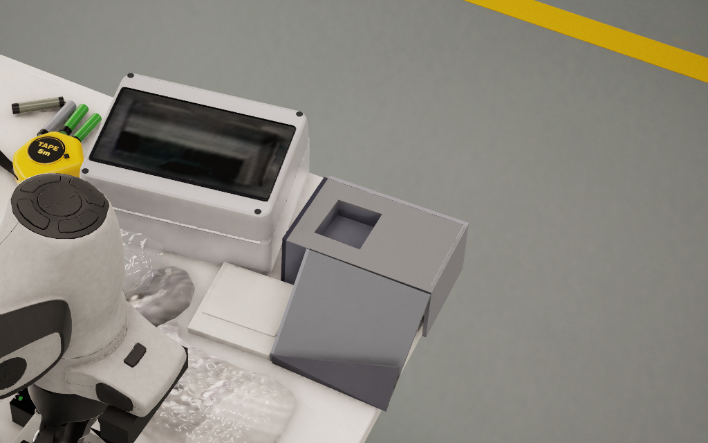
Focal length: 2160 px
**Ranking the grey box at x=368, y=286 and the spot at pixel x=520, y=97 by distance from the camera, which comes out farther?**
The spot at pixel x=520, y=97

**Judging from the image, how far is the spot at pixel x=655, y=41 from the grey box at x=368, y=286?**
Around 142 cm

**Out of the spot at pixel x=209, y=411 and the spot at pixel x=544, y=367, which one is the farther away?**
The spot at pixel x=544, y=367

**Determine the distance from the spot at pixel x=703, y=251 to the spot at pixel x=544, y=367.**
Around 31 cm

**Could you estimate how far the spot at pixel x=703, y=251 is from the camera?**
Around 300 cm

